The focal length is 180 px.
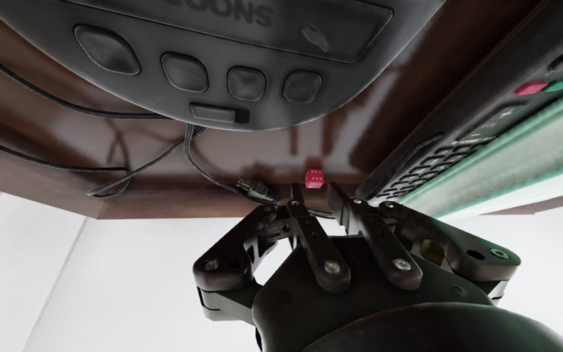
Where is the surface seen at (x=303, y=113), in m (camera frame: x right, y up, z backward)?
(0.007, 0.021, -0.060)

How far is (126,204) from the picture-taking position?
0.642 ft

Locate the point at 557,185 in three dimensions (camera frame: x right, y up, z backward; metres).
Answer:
(0.148, -0.005, -0.098)

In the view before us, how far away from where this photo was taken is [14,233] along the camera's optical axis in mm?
228

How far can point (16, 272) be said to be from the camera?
8.21 inches

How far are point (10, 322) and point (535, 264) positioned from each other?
59.6cm

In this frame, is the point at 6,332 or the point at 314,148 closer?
the point at 314,148

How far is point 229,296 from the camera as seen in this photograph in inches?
2.74

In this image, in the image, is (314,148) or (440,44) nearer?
(440,44)

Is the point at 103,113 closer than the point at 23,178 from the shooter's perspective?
Yes

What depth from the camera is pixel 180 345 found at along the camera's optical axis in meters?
0.19

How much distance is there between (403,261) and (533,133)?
0.09 metres

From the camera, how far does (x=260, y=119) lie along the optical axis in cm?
6.3

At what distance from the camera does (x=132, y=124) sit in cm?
11.6

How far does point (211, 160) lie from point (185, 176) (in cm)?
4.6

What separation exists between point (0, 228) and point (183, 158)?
0.29 m

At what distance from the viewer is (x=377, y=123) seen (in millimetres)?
119

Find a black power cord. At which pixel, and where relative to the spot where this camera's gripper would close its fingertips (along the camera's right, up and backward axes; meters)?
[187, 137], offset (-0.088, 0.039, 0.052)
